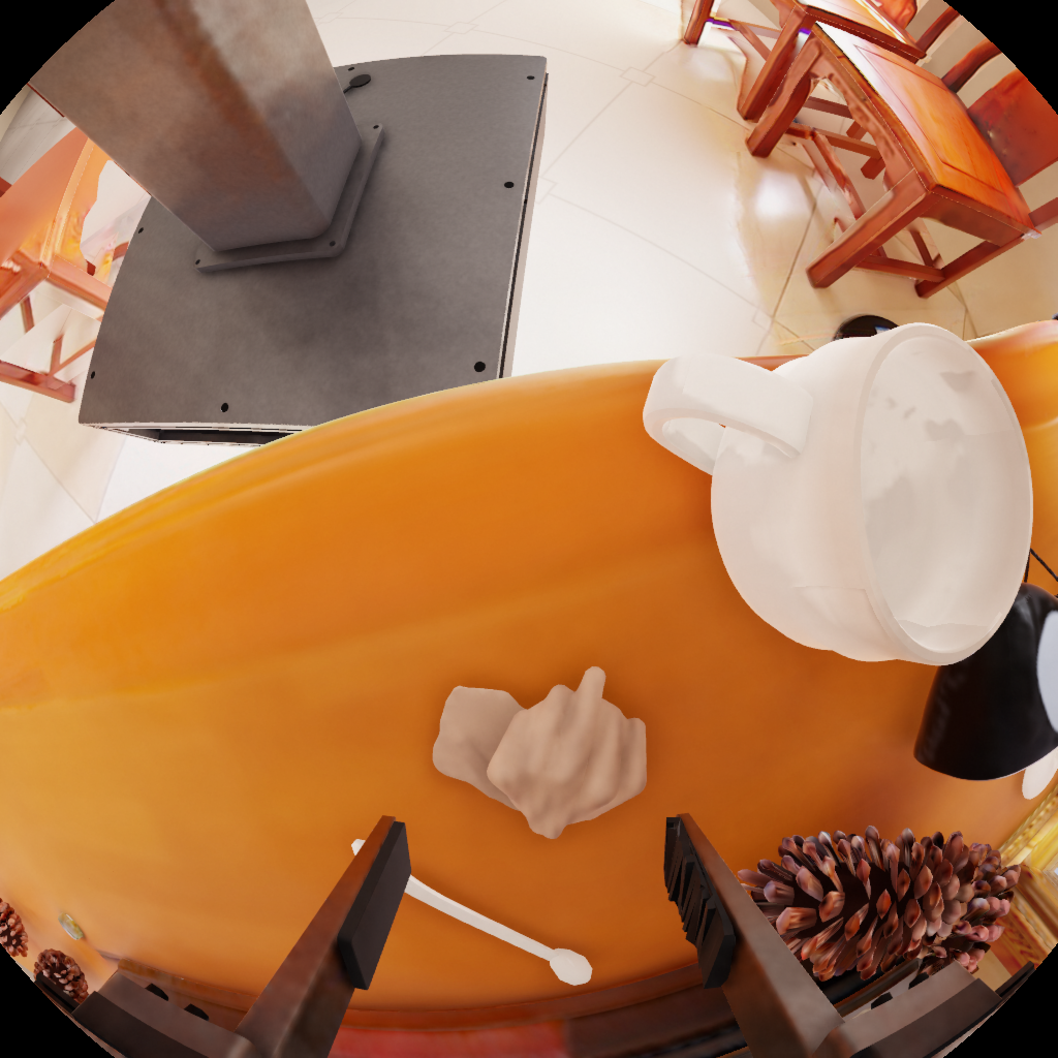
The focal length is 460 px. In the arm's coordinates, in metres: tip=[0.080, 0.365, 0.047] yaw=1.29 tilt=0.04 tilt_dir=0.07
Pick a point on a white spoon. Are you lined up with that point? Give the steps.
White spoon: at (579, 967)
Spot straight below the gripper: (534, 805)
Offset right in the image ≈ 0.020 m
Offset up in the image ≈ -0.099 m
Image right, in the arm's axes = (cos(yaw), sin(yaw)) = (cos(1.29), sin(1.29)) = (0.277, 0.961)
Image up, in the arm's axes = (-sin(yaw), cos(yaw)) = (-0.961, 0.277)
Move = offset right · image right + offset up · image up = 0.020 · (0.277, 0.961) + (-0.099) · (-0.961, 0.277) = (0.101, -0.008) m
Target = tip + move = (0.080, 0.365) + (0.101, -0.008) = (0.181, 0.357) m
Distance to move = √(0.101² + (-0.008)²) = 0.101 m
Lined up (within 0.02 m)? 0.101 ≥ 0.02, so no
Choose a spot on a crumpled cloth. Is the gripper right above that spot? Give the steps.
Crumpled cloth: at (476, 743)
Spot straight below the gripper: (534, 805)
Offset right in the image ≈ -0.019 m
Offset up in the image ≈ 0.018 m
Image right, in the arm's axes = (cos(yaw), sin(yaw)) = (cos(1.29), sin(1.29)) = (0.277, 0.961)
Image up, in the arm's axes = (-sin(yaw), cos(yaw)) = (-0.961, 0.277)
Move = offset right · image right + offset up · image up = -0.019 · (0.277, 0.961) + 0.018 · (-0.961, 0.277) = (-0.023, -0.013) m
Target = tip + move = (0.080, 0.365) + (-0.023, -0.013) = (0.057, 0.352) m
Distance to move = √((-0.023)² + (-0.013)²) = 0.026 m
Lined up (within 0.02 m)? 0.026 ≥ 0.02, so no
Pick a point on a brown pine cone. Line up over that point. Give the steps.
Brown pine cone: at (800, 898)
Spot straight below the gripper: (534, 805)
Offset right in the image ≈ 0.096 m
Offset up in the image ≈ -0.045 m
Image right, in the arm's axes = (cos(yaw), sin(yaw)) = (cos(1.29), sin(1.29)) = (0.277, 0.961)
Image up, in the arm's axes = (-sin(yaw), cos(yaw)) = (-0.961, 0.277)
Move = offset right · image right + offset up · image up = 0.096 · (0.277, 0.961) + (-0.045) · (-0.961, 0.277) = (0.070, 0.080) m
Target = tip + move = (0.080, 0.365) + (0.070, 0.080) = (0.150, 0.445) m
Distance to move = √(0.070² + 0.080²) = 0.106 m
Lined up already (within 0.02 m)? 0.106 ≥ 0.02, so no
